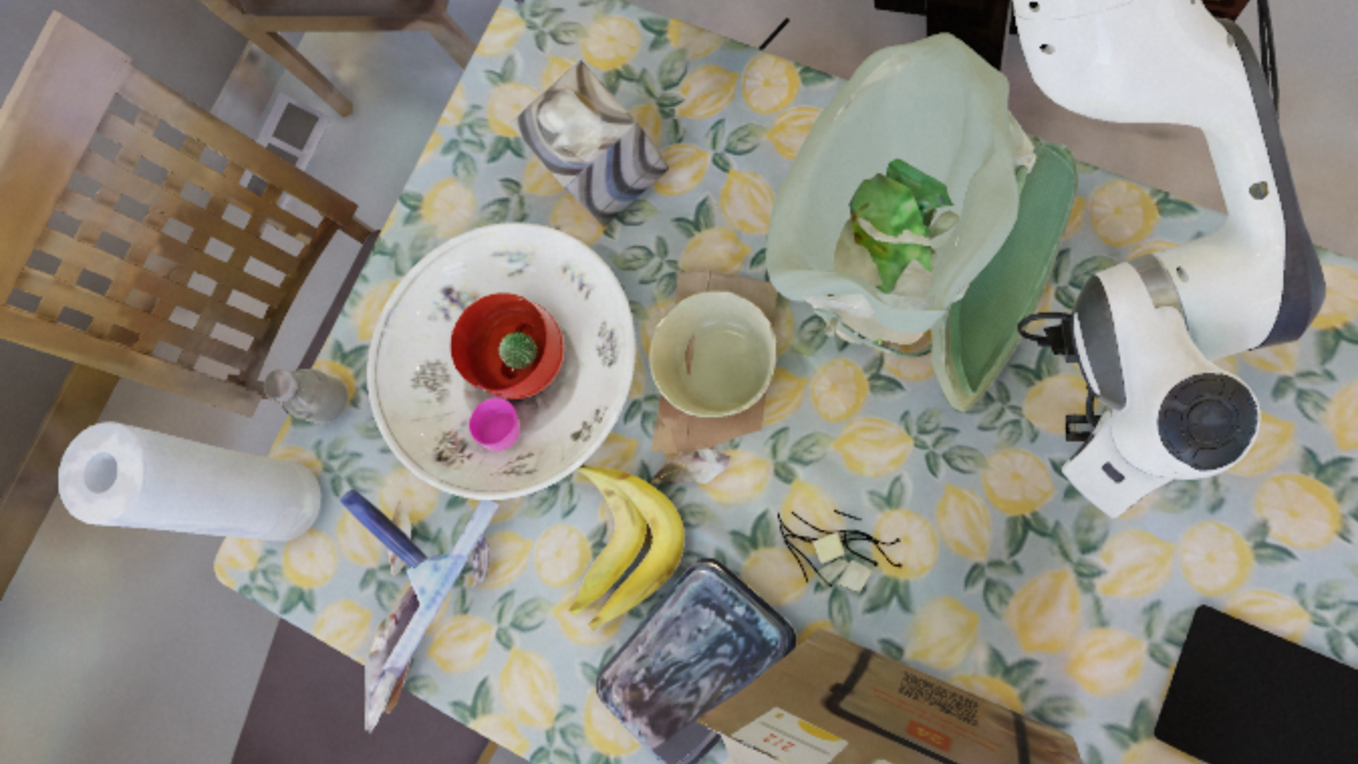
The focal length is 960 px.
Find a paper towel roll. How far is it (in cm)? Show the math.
Position in the image: (148, 496)
Edges: (58, 469), (320, 492)
Size in the image = √((320 - 58)² + (492 - 469)²) = 263 px
Actual size ≈ 28.2 cm
Distance = focal length × actual size / size in the image = 960 × 28.2 / 263 = 102.9 cm
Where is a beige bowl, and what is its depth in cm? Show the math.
Position in the image: (748, 335)
Edges: (648, 353), (777, 353)
Size in the image = 777 - 648 = 129 px
Actual size ≈ 14.7 cm
Distance = focal length × actual size / size in the image = 960 × 14.7 / 129 = 109.4 cm
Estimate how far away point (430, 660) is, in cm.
115.4
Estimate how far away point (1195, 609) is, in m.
1.012
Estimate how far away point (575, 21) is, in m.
1.264
